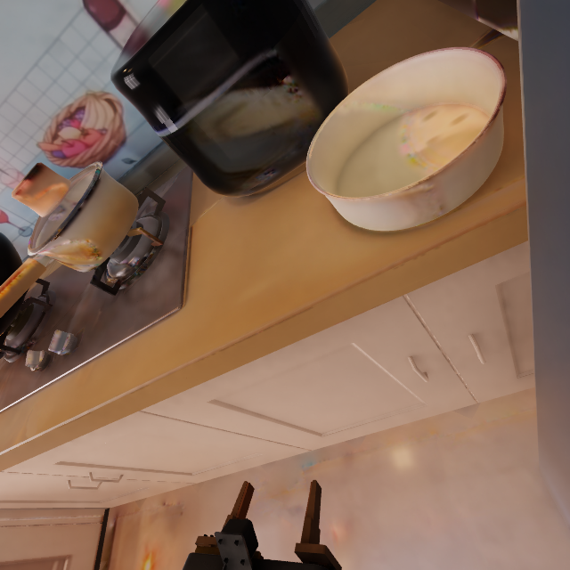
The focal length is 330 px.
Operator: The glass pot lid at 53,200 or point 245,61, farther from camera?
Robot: glass pot lid at 53,200
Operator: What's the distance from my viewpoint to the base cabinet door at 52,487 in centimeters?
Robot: 101.9
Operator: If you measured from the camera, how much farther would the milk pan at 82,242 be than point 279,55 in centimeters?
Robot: 18.4
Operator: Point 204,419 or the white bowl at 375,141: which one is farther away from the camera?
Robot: point 204,419
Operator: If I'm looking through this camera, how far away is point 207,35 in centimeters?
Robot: 33.4
